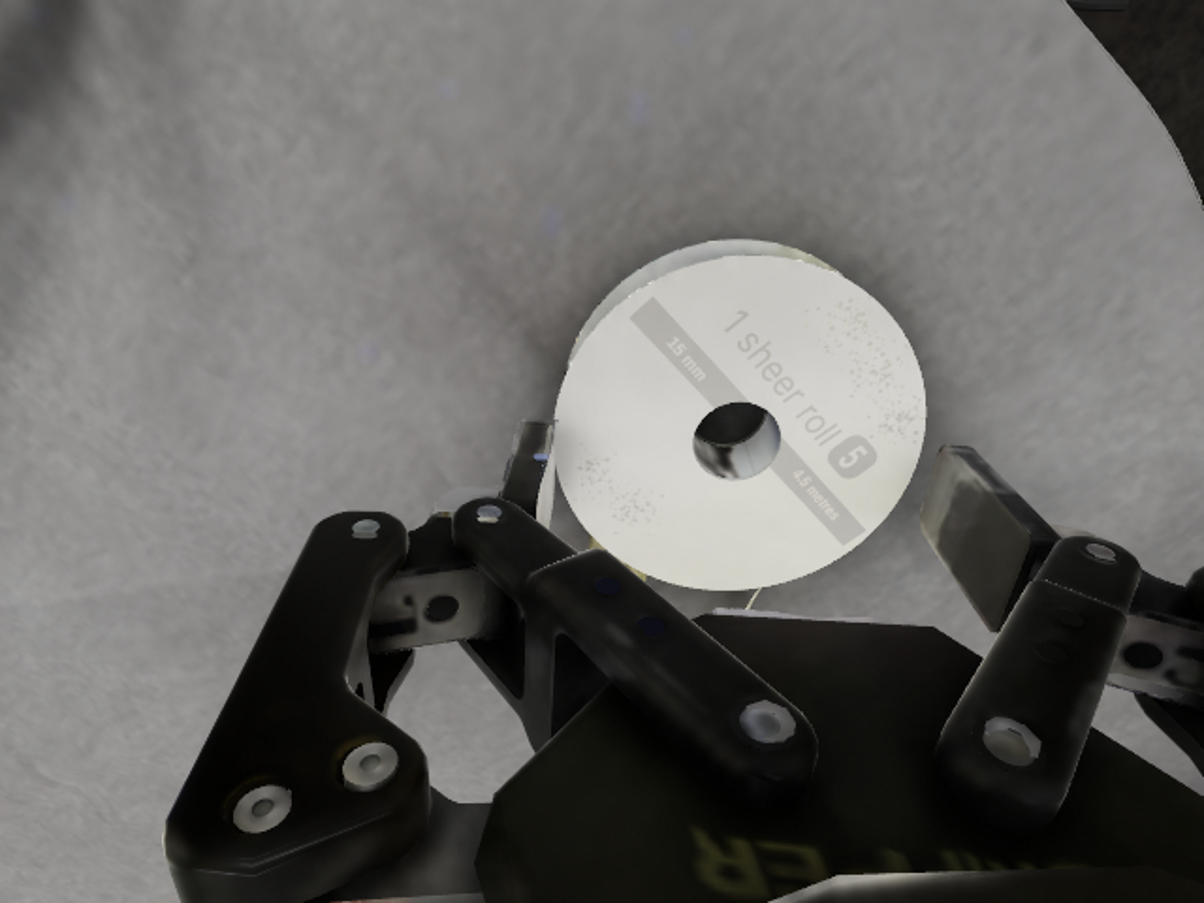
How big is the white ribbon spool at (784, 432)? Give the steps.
Real span ≈ 8.1 cm
Opposite edges: (566, 371), (913, 468)
Apparent span = √((913 − 566)² + (468 − 371)²) = 360 px
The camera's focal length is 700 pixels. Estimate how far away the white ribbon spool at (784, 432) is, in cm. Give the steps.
Depth = focal length × real span / apparent span = 700 × 8.1 / 360 = 15.8 cm
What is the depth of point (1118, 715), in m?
0.217
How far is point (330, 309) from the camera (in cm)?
16.7
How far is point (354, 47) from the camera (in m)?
0.144
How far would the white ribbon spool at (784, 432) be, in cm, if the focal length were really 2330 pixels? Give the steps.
Depth = focal length × real span / apparent span = 2330 × 8.1 / 360 = 52.4 cm
